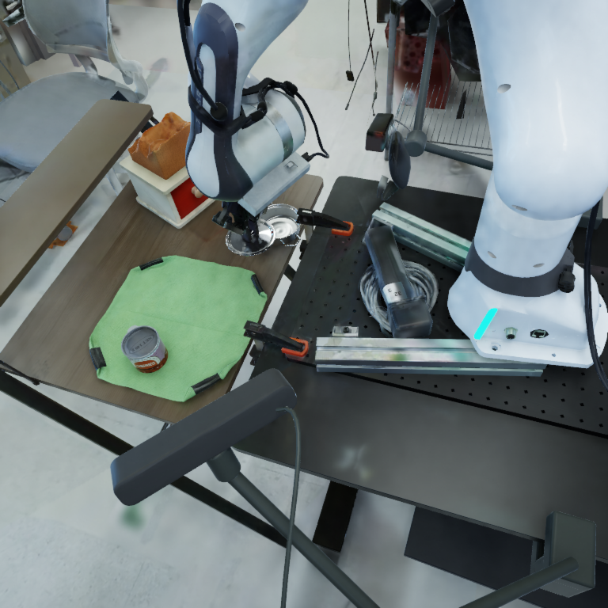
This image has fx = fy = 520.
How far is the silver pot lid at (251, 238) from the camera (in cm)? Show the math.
Physical span ≈ 9.6 cm
Opposite edges: (228, 247), (275, 231)
Apparent span = √((275 - 228)² + (247 - 231)²) = 50 px
Depth = focal length · physical span / apparent span = 520 · 9.6 / 50 = 99.8 cm
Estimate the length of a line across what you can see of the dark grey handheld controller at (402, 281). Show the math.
Physical span ≈ 12.7 cm
Opposite edges: (361, 280), (437, 283)
Apparent span = √((437 - 361)² + (283 - 280)²) = 76 px
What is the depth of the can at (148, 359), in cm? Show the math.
Physical span ≈ 6.1 cm
Opposite edges: (136, 368), (166, 348)
Apparent span = √((166 - 136)² + (368 - 348)²) = 36 px
Depth = focal length · physical span / apparent span = 520 · 6.1 / 36 = 88.1 cm
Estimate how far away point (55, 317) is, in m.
1.01
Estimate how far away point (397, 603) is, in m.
1.30
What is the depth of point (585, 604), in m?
1.13
